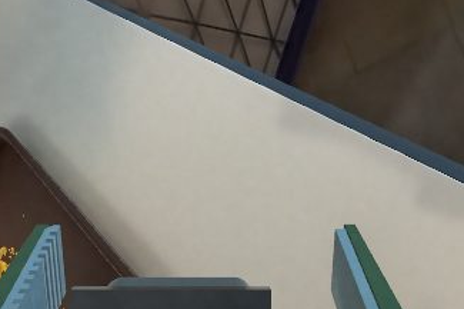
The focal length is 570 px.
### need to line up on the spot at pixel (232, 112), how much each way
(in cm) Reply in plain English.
The horizontal and vertical correction to target the spot at pixel (232, 112) is 1.5cm right and 0.7cm up.

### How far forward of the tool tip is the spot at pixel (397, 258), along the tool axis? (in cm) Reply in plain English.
The forward distance from the fingertips along the gripper's axis to the spot at pixel (397, 258) is 4.1cm.

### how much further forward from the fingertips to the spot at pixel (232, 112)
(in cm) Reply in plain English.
Moving straight along its axis, the tool tip reaches the level of the spot at pixel (232, 112) after 12.4cm.

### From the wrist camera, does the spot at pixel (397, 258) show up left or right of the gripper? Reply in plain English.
To center on the spot at pixel (397, 258), the arm must translate right.

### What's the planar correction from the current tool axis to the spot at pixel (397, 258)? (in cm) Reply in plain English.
The in-plane displacement from the gripper axis to the spot at pixel (397, 258) amounts to 7.8cm right and 2.6cm down.

